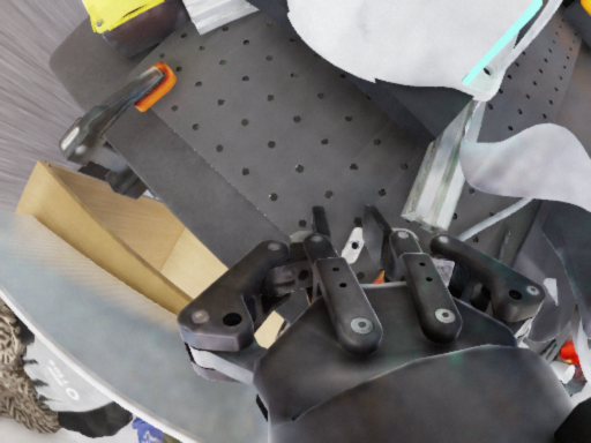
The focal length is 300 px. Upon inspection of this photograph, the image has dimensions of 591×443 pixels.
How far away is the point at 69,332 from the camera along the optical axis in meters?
0.128

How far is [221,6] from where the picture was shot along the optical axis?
17.9 centimetres

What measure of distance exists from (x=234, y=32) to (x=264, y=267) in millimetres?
196

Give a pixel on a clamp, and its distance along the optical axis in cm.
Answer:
(120, 179), 24.5 cm

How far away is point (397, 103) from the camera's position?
15.5cm

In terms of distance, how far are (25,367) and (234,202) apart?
311 millimetres

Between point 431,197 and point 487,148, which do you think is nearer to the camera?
point 487,148

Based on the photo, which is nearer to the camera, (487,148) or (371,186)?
(487,148)

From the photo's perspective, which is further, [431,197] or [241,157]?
[241,157]

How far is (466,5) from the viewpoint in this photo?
0.091 metres

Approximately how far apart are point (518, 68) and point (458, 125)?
135 millimetres

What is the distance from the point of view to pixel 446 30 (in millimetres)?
109

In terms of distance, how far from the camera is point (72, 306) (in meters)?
0.156

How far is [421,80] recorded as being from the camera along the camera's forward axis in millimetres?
147

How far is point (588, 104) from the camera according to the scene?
0.212 metres

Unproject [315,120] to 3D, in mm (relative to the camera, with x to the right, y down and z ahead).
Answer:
(14, -69, 196)

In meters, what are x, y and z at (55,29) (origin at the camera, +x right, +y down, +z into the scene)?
(-0.416, -0.334, 0.318)

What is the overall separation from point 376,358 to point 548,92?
310 mm
